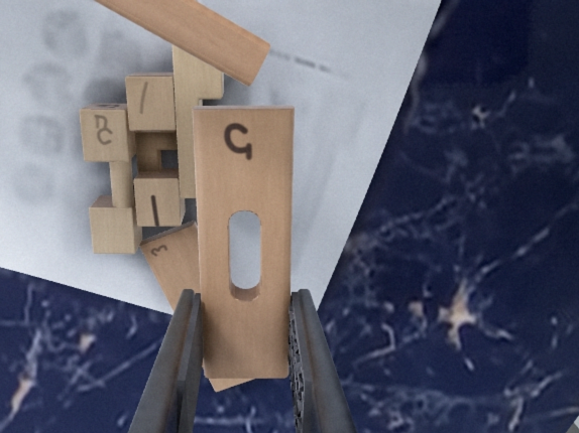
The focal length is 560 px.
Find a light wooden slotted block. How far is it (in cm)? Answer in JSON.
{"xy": [224, 153], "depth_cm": 16.0}
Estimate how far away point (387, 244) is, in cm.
27.6
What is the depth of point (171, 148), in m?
0.245
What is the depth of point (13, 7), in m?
0.233
